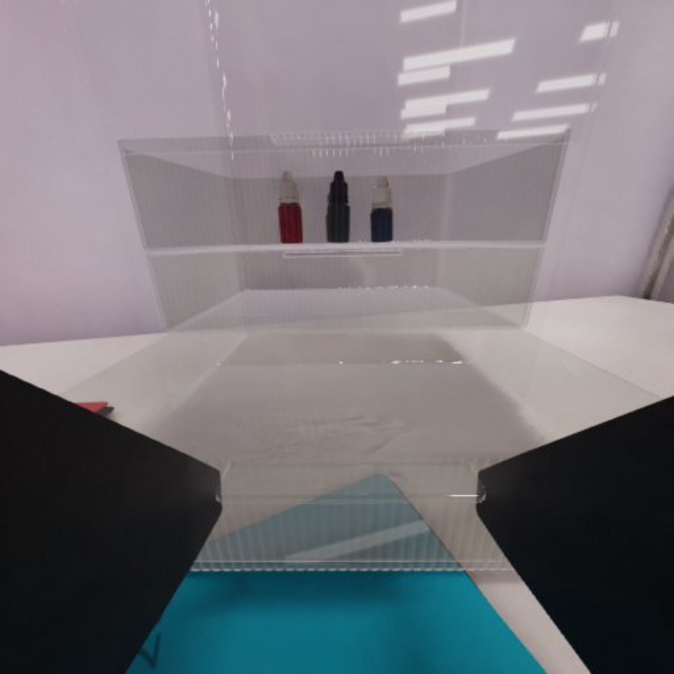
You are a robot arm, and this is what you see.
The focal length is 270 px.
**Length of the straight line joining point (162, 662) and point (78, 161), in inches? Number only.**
17.8

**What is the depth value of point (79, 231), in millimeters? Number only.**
334

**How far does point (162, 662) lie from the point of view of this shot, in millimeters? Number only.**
74

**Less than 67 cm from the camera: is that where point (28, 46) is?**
Yes.

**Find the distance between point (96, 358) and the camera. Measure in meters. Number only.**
0.287

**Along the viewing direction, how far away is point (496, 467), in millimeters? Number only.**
61

